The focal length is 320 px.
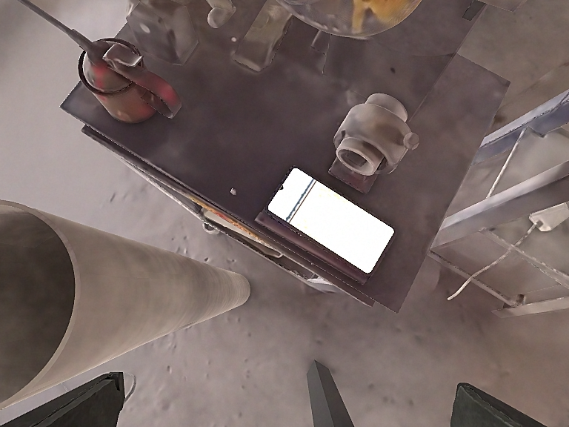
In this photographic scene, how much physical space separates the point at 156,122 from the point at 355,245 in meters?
0.318

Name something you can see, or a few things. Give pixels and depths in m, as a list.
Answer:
- mobile phone (304,214): 0.423 m
- grey metal pipe fitting (390,144): 0.327 m
- red oil can (112,78): 0.370 m

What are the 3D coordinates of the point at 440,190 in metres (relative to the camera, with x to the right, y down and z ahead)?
(0.214, -0.031, 0.445)

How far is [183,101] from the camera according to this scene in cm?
45.6

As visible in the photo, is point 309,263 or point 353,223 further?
point 309,263

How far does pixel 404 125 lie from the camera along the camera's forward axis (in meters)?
0.332

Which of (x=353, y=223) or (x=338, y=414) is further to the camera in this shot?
(x=338, y=414)

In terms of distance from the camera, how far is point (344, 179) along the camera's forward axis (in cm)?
43.5

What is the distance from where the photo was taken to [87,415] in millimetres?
74

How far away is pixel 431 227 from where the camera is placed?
436mm

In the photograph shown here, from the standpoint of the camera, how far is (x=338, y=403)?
735 mm

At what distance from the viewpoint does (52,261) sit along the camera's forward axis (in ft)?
0.952

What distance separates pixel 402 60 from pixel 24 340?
1.477 feet

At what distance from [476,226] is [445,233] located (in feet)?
0.397

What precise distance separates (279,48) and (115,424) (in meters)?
0.489

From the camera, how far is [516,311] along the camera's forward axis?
3.286 ft

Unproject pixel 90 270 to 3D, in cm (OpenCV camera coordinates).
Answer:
(-10.8, 3.2, 18.2)

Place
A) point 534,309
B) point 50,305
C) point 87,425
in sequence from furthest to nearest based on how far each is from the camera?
1. point 534,309
2. point 50,305
3. point 87,425
